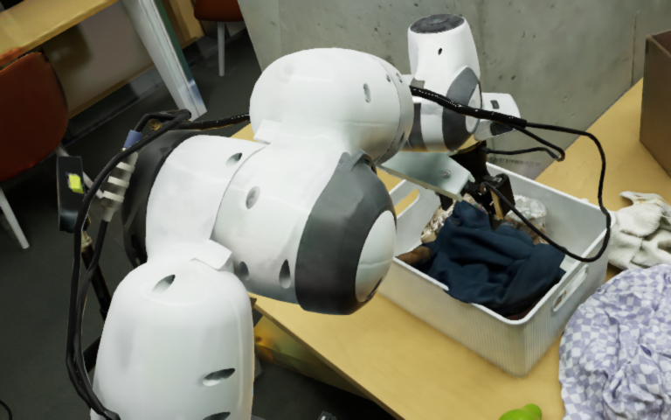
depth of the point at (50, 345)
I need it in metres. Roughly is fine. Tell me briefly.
About 2.53 m.
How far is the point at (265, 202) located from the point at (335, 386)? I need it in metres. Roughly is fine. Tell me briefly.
Around 1.74 m.
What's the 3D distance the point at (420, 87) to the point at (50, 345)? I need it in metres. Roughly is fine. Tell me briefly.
2.16 m
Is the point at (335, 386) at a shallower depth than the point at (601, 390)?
no
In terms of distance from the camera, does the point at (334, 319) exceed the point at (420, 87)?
yes
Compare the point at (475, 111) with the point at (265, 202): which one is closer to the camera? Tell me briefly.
It looks like the point at (265, 202) is nearer.
